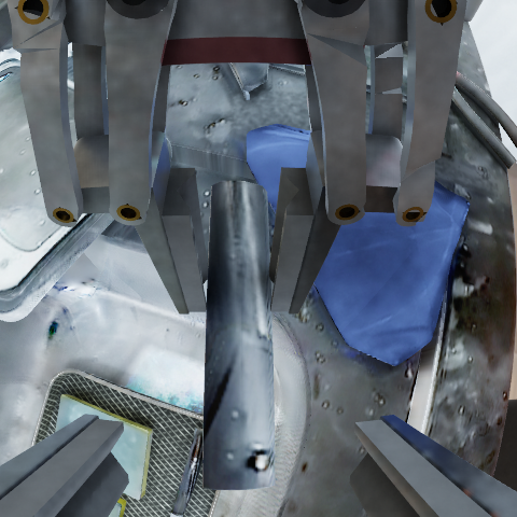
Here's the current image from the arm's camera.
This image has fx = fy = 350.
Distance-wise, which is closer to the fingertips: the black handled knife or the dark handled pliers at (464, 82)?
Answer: the black handled knife
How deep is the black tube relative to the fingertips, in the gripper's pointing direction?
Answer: 4.1 cm
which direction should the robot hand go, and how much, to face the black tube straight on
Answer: left by 0.4 cm; up by 2.5 cm
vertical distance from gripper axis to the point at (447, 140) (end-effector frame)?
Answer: up by 17.4 cm
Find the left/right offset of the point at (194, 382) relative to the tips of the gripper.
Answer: left by 5.4 cm
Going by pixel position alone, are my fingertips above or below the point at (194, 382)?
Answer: below
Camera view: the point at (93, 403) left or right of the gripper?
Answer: left
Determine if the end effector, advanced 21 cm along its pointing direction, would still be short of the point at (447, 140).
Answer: no
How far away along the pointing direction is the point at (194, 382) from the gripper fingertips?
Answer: 30.2 cm
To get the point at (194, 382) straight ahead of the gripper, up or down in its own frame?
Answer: down
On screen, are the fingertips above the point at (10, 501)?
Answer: yes
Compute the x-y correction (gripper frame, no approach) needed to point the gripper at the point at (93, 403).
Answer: left by 17.6 cm; down by 9.1 cm
